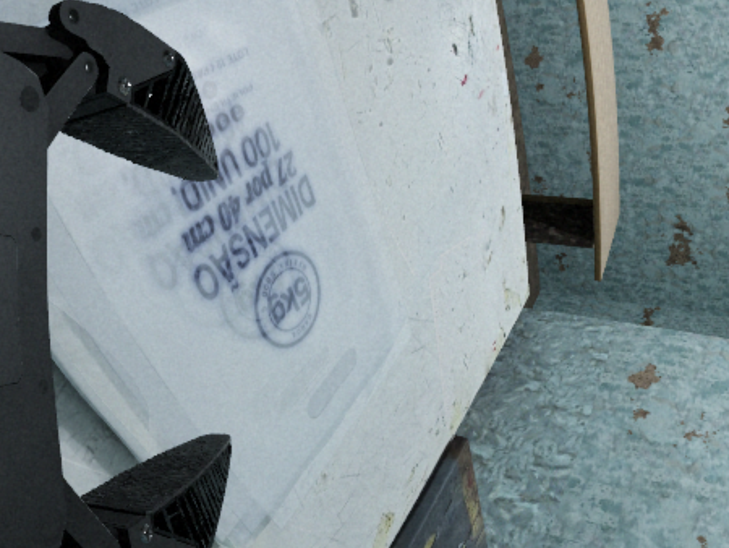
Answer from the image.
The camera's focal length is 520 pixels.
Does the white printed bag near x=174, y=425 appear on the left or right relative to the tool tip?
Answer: left
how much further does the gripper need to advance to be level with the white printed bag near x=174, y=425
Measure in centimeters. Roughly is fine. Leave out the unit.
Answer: 11
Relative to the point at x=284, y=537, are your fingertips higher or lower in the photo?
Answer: higher
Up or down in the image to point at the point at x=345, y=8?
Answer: up
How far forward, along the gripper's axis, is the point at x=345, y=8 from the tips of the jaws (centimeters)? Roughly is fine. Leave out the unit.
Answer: 28
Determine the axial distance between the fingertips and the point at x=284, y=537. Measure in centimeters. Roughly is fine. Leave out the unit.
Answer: 29
